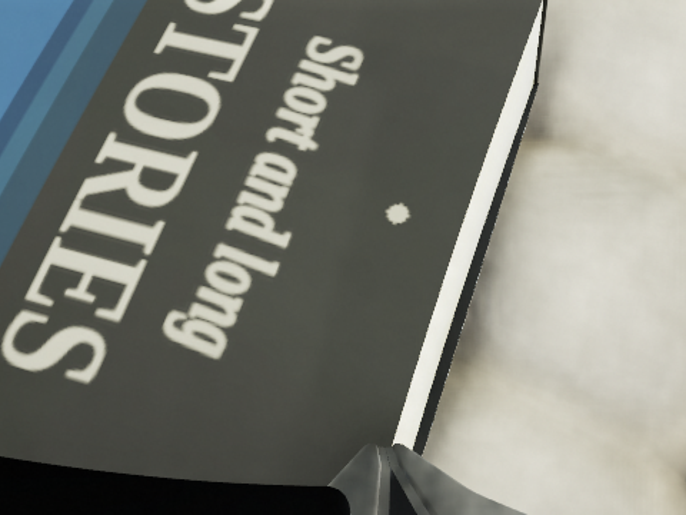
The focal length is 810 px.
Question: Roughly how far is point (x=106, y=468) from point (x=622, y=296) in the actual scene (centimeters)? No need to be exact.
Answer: Looks like 12 centimeters.

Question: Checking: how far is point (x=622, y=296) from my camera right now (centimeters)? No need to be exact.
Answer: About 20 centimeters from the camera.

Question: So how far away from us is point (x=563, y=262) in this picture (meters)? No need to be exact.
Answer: The depth is 0.20 meters.

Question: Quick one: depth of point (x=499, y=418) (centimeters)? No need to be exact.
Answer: Maybe 19 centimeters.

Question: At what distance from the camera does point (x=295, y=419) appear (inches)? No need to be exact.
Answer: Its depth is about 6 inches.

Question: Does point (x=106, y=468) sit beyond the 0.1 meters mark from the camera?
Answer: yes

